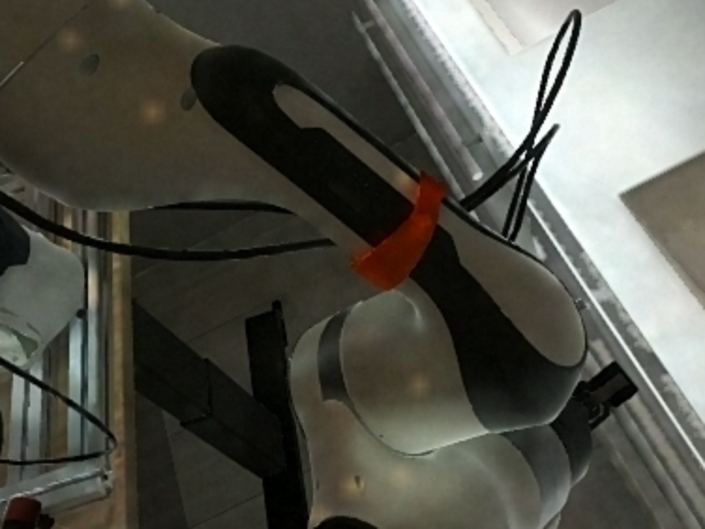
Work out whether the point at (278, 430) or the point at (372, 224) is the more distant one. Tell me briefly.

I think the point at (278, 430).

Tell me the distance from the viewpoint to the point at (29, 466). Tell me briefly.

Maybe 836 mm.

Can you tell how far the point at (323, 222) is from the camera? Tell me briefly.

The point at (323, 222) sits about 365 mm away.

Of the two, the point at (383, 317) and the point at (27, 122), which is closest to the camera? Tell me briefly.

The closer one is the point at (27, 122).

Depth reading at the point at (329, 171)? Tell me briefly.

Maybe 354 mm.

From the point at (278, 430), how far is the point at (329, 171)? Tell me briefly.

Straight line: 1182 mm.

